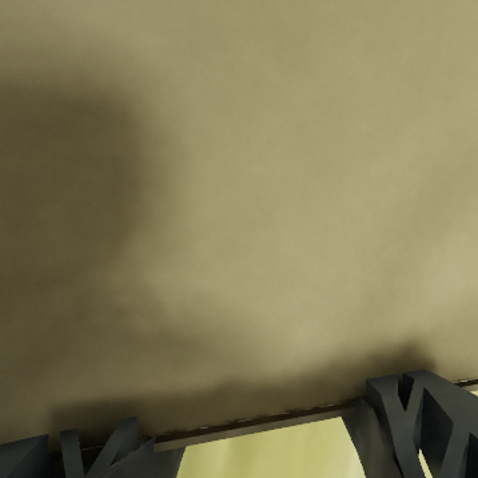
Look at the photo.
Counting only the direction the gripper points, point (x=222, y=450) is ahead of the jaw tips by 49 millimeters.
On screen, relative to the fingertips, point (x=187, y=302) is higher.
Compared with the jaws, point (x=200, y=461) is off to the left.
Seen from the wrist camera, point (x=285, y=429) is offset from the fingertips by 1 millimeter to the right.
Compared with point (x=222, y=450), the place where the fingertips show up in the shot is higher.
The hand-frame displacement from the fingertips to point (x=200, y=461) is 34 millimeters to the left, 78 millimeters down and 46 millimeters forward.
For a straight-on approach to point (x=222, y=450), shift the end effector 25 millimeters to the left and 76 millimeters down.
